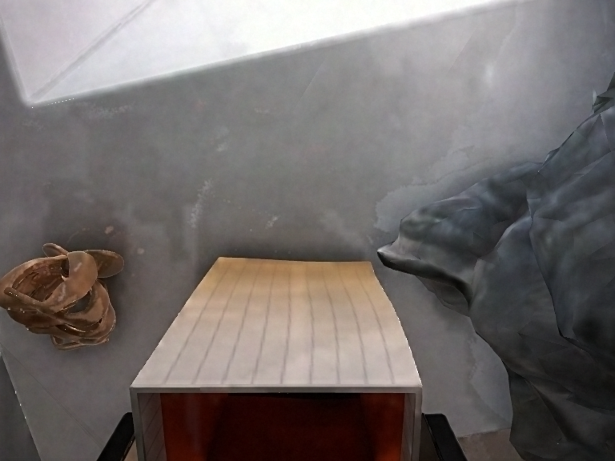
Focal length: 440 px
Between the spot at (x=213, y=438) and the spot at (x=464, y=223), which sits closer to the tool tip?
When the spot at (x=213, y=438) and the spot at (x=464, y=223) are compared by distance to the fingertips, the closer is the spot at (x=213, y=438).
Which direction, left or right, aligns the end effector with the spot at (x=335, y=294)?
Horizontally, the spot at (x=335, y=294) is offset from the gripper to the right.
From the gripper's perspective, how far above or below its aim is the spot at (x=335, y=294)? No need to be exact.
Aligning the fingers with the spot at (x=335, y=294), as seen in the wrist camera, takes a vertical move of 4 cm up.
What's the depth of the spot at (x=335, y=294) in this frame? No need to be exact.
The camera depth at the spot at (x=335, y=294) is 16 cm.
